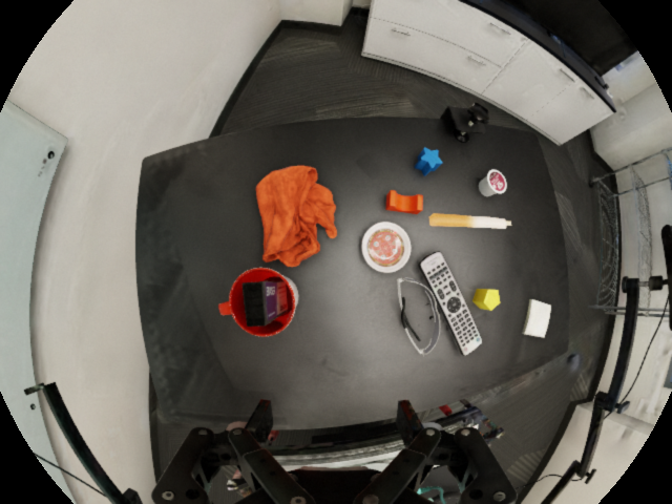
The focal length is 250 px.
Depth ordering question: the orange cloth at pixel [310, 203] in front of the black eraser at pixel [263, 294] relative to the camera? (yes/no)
no
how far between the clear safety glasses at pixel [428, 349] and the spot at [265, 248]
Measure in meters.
approx 0.336 meters
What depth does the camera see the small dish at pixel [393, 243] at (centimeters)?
I'd say 42.9 centimeters.
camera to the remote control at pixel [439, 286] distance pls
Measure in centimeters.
40.8 centimeters from the camera.
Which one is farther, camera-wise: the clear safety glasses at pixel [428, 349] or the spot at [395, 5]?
It would be the spot at [395, 5].
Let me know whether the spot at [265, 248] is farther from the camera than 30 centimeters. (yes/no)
yes
